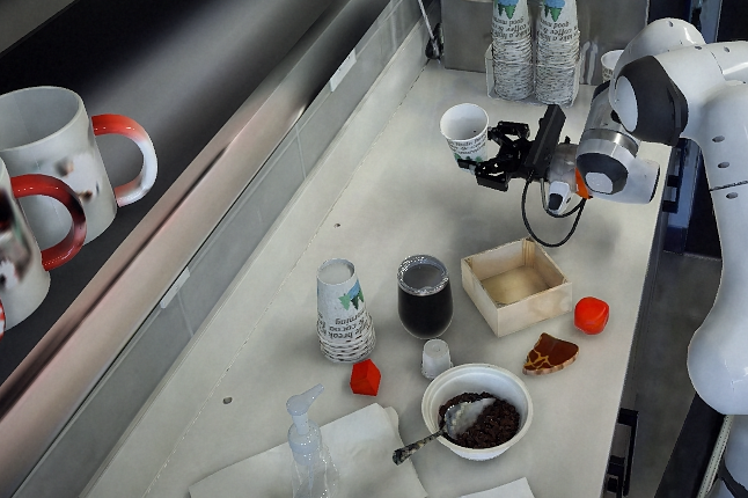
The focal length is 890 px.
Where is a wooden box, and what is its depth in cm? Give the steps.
Pixel: (535, 284)
Edge pixels: (472, 301), (560, 268)
Size in the image = √((560 - 472)² + (301 - 268)²) = 94 px
Actual size ≈ 15.3 cm
Distance from the camera = focal length × actual size / size in the image = 890 × 15.3 / 94 = 144.9 cm
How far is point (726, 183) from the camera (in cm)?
98.1
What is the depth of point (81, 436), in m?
1.11
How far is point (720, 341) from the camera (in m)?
0.94
